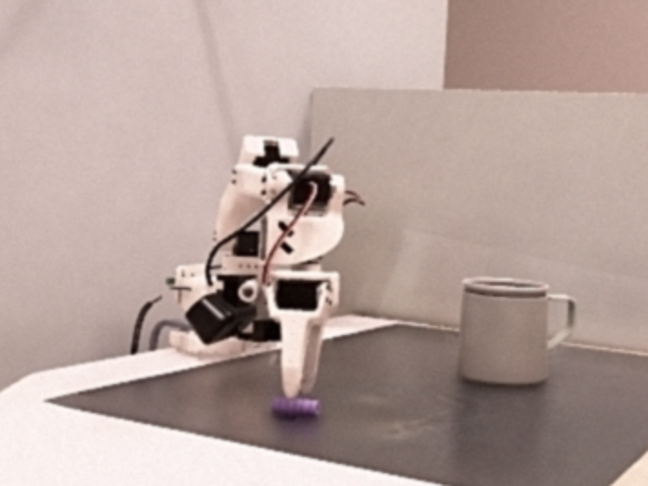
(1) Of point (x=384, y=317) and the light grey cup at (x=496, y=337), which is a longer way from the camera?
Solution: point (x=384, y=317)
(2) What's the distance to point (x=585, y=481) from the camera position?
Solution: 581 mm
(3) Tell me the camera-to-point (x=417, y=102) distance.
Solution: 1262 mm
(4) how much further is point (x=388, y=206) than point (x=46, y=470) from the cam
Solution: 701 mm
